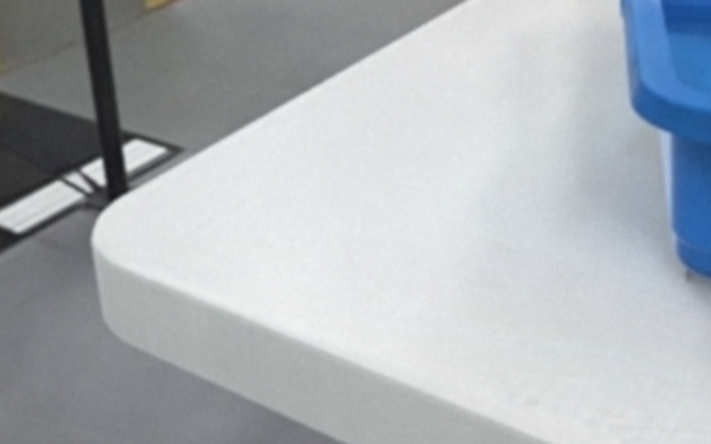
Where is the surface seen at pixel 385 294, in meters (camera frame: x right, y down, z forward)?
(0.011, 0.025, 0.361)

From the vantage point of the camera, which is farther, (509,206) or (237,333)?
(509,206)

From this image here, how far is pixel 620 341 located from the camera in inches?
13.28

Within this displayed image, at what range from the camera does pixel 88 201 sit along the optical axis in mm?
1928

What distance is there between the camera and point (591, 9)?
0.627m

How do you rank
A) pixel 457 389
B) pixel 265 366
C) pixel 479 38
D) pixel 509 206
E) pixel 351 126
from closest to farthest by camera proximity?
pixel 457 389 → pixel 265 366 → pixel 509 206 → pixel 351 126 → pixel 479 38

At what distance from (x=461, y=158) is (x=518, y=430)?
175 millimetres

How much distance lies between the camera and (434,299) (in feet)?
1.175

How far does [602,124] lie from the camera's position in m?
0.483

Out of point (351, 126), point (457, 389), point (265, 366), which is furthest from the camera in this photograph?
point (351, 126)

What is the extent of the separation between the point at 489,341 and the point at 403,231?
0.075 m

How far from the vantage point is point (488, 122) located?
1.593ft

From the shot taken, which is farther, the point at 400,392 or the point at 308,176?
the point at 308,176

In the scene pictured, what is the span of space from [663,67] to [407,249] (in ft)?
0.372

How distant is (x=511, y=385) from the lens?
12.51 inches

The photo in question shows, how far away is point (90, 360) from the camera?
1527mm

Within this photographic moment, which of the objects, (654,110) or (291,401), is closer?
(654,110)

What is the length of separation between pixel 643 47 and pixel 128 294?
206mm

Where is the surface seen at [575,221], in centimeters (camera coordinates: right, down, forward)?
(8.7, 0.0, 40.5)

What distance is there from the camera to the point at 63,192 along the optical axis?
78.13 inches

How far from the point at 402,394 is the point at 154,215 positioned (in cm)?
14.1

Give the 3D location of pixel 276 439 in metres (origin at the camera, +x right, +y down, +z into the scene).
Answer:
(-0.106, 0.292, 1.379)
